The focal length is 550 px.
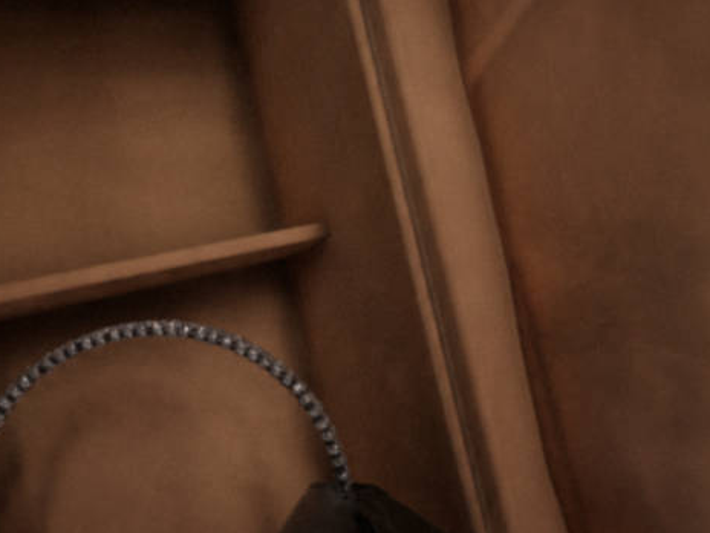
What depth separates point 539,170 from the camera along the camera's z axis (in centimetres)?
9.3

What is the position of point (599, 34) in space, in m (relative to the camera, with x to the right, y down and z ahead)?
(0.035, -0.034, 0.084)

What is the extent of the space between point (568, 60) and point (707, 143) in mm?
23

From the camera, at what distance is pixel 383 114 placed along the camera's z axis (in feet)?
0.29

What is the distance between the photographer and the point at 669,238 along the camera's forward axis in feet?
0.26

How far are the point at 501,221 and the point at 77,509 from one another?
10.5 centimetres

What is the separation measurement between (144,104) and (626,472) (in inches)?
4.88

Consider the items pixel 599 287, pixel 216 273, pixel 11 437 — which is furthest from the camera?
pixel 216 273

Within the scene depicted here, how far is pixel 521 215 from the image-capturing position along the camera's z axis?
0.10 metres

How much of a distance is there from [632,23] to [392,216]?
0.04m

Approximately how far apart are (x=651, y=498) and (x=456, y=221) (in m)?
0.05

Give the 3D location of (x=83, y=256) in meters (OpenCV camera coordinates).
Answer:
(-0.061, -0.002, 0.120)

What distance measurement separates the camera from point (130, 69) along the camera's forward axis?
0.426 ft

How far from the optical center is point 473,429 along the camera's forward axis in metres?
0.09

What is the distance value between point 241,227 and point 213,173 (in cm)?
1.5

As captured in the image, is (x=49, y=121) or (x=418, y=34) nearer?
(x=418, y=34)

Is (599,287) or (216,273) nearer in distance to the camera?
(599,287)

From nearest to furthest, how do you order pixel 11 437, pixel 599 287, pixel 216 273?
pixel 599 287
pixel 11 437
pixel 216 273

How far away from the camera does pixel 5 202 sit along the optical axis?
0.376ft

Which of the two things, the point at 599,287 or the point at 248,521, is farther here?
the point at 248,521

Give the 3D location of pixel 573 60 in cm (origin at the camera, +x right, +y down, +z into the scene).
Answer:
(3.3, -3.1, 8.7)

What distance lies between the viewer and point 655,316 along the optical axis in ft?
0.27

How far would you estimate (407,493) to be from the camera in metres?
0.10
